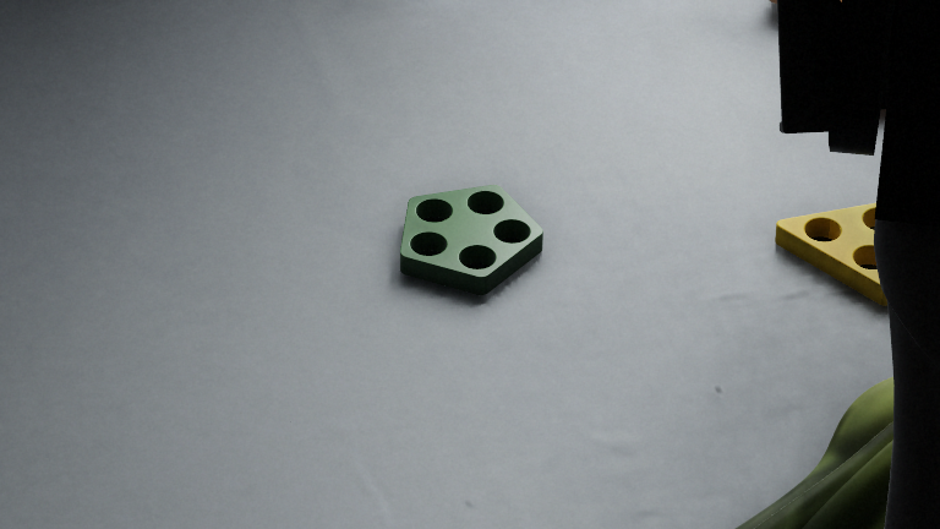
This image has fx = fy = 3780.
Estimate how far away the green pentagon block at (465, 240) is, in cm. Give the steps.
Real size ≈ 5.0 cm
Endpoints: (401, 240), (543, 240)
Size in the image = 543 − 401 = 142 px
Depth = focal length × real size ÷ size in the image = 3780 × 5.0 ÷ 142 = 133.1 cm
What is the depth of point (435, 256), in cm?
131.4
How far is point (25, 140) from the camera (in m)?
1.375
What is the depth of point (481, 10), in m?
1.438
